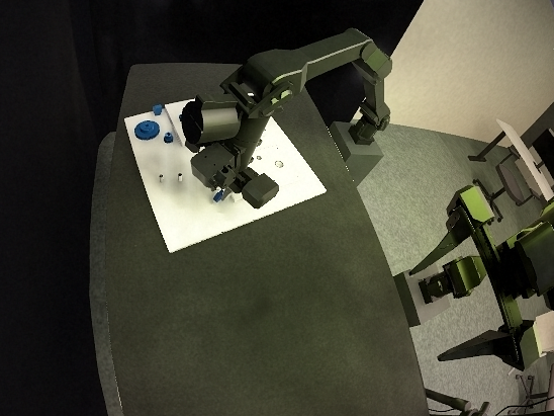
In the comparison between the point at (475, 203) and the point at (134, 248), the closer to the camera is the point at (475, 203).
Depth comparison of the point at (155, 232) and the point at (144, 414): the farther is the point at (155, 232).
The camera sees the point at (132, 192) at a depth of 48.2 cm.
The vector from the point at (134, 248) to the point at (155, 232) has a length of 5.0 cm.
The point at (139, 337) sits 35.6 cm from the camera.
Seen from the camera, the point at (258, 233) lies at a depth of 52.3 cm.
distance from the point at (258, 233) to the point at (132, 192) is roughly 27.1 cm
